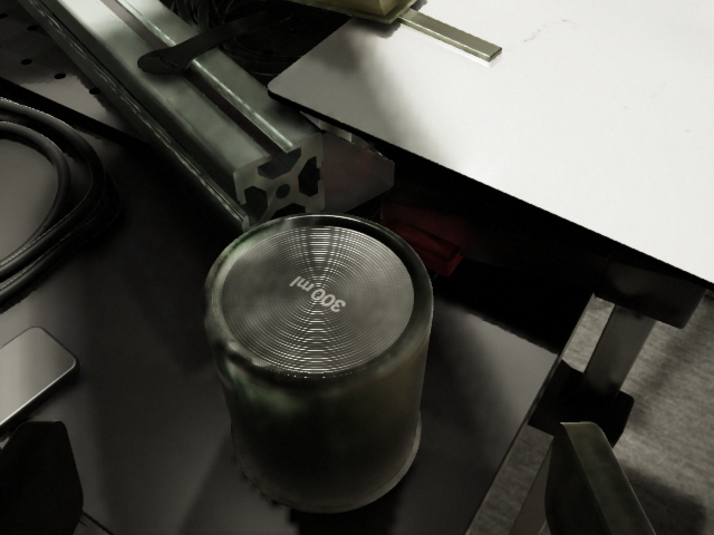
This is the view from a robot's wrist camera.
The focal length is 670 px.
farthest of the metal cup at (301, 319) and the black strap at (219, 36) = the black strap
the cable coil at (41, 237) camera distance = 26.7 centimetres
the surface at (182, 226) camera range = 28.9 centimetres
viewer distance to the surface at (602, 399) = 27.5 centimetres
the surface at (267, 533) z-depth = 20.2 centimetres
depth at the surface at (320, 226) = 19.1 centimetres
the surface at (630, 407) camera distance = 27.7 centimetres
the surface at (587, 65) camera distance = 27.4 centimetres
